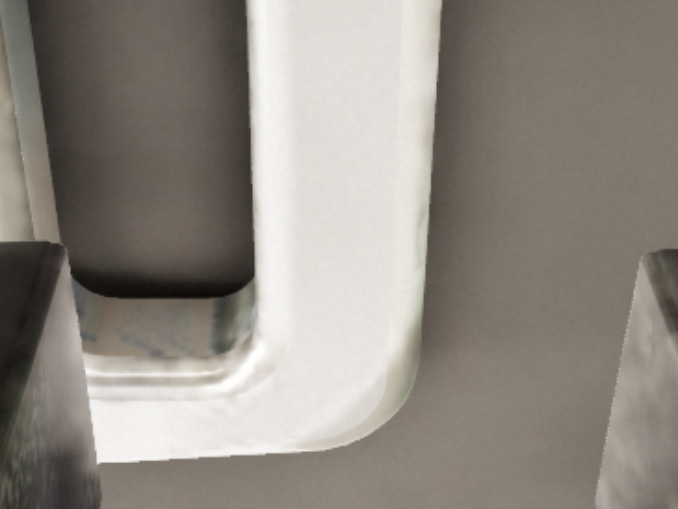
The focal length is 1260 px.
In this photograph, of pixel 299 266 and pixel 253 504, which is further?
pixel 253 504

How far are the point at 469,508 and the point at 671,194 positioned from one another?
63 mm

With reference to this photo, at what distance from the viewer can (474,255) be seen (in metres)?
0.17

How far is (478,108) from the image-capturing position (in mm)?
159

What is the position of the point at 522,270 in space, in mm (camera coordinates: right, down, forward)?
(25, 2, 174)

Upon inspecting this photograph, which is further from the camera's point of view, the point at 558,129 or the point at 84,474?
the point at 558,129

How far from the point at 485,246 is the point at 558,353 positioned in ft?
0.07

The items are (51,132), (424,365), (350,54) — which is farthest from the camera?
(424,365)

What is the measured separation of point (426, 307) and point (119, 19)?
0.06 meters

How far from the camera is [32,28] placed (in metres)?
0.15

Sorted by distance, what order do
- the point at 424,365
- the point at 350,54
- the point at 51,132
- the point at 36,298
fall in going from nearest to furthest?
the point at 36,298 → the point at 350,54 → the point at 51,132 → the point at 424,365

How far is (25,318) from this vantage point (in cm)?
6.6

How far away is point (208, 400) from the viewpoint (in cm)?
15.9

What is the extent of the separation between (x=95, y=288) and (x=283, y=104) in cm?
5.3

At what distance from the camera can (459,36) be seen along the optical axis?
0.15 metres

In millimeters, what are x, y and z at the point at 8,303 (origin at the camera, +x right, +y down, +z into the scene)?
(-18, 3, 67)

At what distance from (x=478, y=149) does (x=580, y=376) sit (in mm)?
42

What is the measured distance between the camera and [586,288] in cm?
17.6

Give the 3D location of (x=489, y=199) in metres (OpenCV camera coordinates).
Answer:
(0.020, -0.007, 0.167)

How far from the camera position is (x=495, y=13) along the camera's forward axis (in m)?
0.15

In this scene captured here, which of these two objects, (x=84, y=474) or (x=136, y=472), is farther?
(x=136, y=472)

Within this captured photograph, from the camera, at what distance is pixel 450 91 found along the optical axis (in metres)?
0.16

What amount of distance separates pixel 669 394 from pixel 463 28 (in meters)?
0.09
